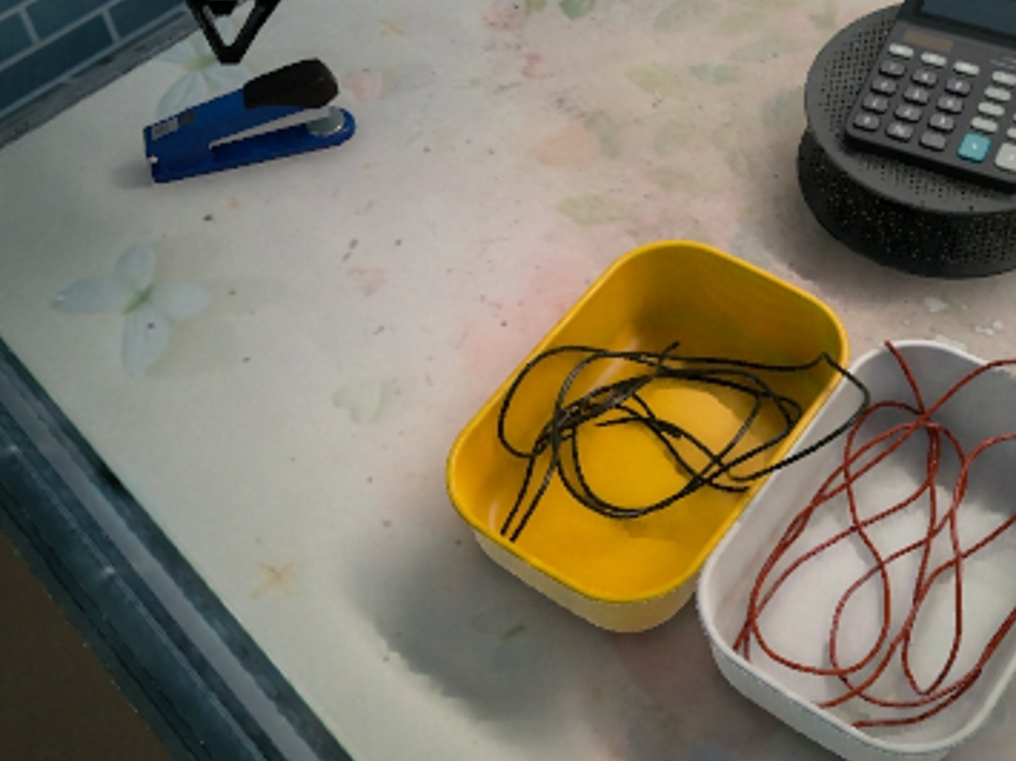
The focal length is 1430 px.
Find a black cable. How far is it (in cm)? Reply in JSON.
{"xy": [548, 433], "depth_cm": 85.2}
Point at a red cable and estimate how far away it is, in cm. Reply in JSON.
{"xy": [925, 699], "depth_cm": 77.1}
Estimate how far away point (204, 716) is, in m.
0.83
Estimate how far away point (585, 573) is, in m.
0.84
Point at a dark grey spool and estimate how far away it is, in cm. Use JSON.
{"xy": [960, 221], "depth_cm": 96.8}
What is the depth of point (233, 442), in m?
0.92
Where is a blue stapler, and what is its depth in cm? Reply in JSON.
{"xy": [253, 133], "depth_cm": 104.5}
